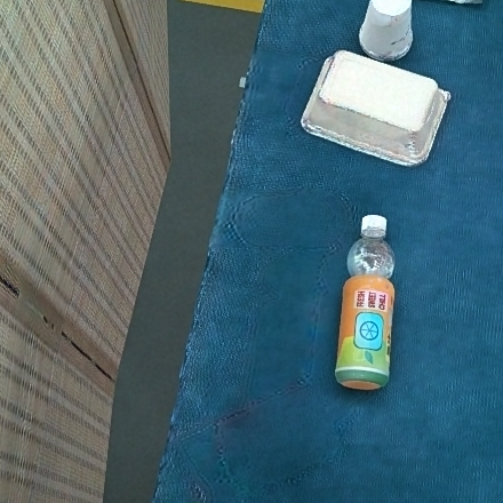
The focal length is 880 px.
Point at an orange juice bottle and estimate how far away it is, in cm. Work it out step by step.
Location: (366, 327)
Edge pixels: (360, 388), (373, 228)
Size in pixels = sqrt((373 - 360)**2 + (388 - 228)**2) = 161 px
Real size ~ 19.2 cm
Depth = focal length * real size / size in pixels = 880 * 19.2 / 161 = 104.9 cm
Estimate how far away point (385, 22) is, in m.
1.140
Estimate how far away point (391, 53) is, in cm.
119.7
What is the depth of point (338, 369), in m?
1.005
